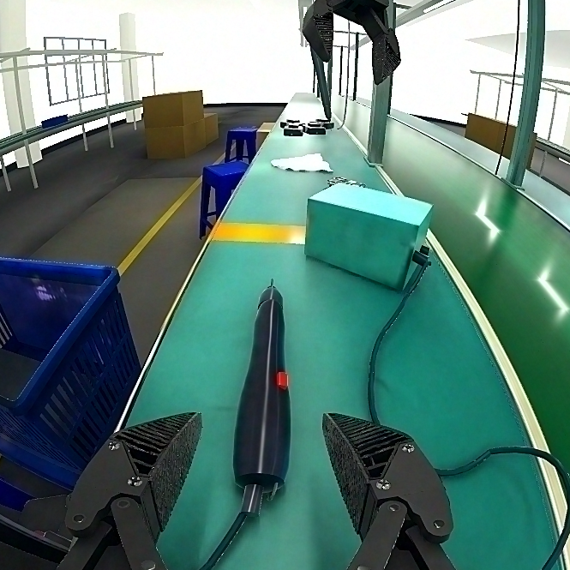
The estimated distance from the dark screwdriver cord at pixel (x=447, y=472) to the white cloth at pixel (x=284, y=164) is 79.7 centimetres.
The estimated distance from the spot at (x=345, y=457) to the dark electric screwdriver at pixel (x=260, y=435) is 9.8 centimetres.
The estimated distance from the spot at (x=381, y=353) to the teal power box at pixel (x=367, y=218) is 16.1 centimetres.
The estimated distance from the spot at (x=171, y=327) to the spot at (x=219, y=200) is 135.6 centimetres.
